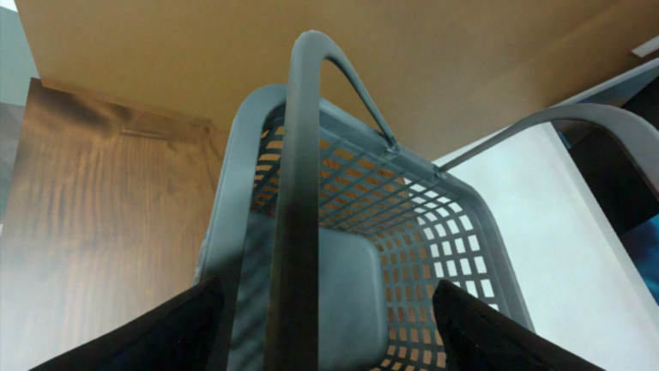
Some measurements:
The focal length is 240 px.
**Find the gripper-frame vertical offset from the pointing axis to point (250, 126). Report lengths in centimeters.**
up 5.0

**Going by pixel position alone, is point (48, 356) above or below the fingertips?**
below

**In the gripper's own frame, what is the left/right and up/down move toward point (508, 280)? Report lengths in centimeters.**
right 26.5 and down 18.7

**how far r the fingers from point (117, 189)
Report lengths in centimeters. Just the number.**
36.9

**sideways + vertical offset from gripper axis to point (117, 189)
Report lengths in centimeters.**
left 28.6 and down 4.9

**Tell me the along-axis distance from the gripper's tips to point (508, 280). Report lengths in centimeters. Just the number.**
21.4

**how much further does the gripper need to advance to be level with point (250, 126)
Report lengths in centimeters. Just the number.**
9.4

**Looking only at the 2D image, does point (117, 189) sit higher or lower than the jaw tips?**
higher

